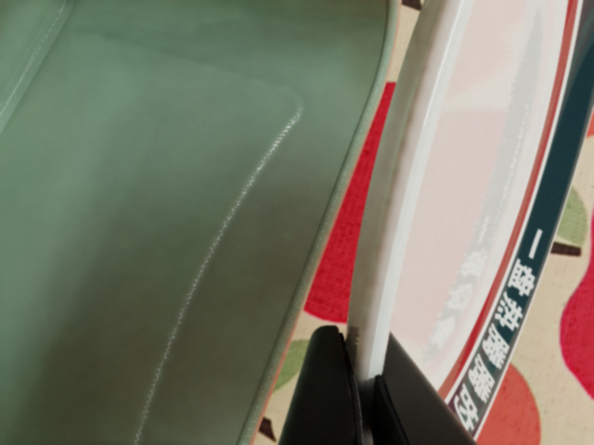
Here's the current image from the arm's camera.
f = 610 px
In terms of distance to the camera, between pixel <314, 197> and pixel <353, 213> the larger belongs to pixel <353, 213>.
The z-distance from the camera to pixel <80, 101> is 0.327 meters.
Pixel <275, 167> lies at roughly 0.303 meters from the camera.
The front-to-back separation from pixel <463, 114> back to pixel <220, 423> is 0.135 meters.
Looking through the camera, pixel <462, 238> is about 0.162 meters away.
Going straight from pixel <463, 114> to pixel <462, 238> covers 0.043 meters.
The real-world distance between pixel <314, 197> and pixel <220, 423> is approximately 0.112 meters.
